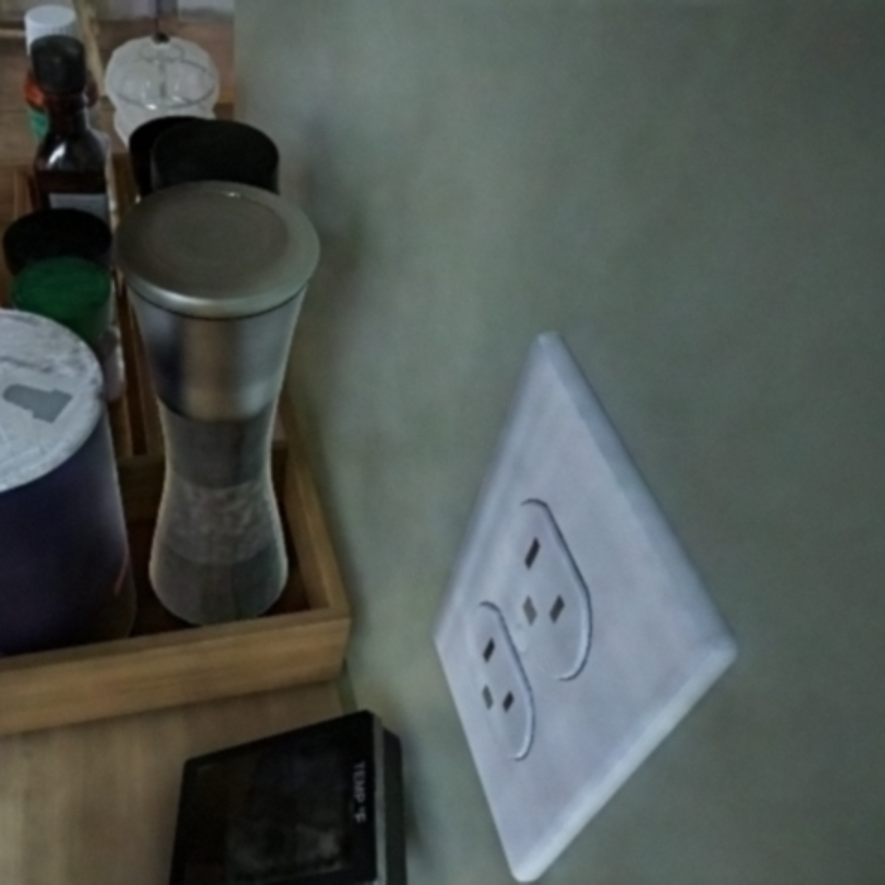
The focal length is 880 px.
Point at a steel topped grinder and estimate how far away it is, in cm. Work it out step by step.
Position in the image: (225, 561)
Opposite edges: (159, 511), (277, 511)
Span in pixels = 277 − 159 = 118 px
True span ≈ 5.0 cm
Distance = focal length × true span ÷ span in pixels = 880 × 5.0 ÷ 118 = 37.3 cm
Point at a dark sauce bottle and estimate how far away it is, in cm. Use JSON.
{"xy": [83, 165], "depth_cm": 46.6}
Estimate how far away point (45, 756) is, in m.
0.36
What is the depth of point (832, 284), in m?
0.10
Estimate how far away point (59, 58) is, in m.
0.43
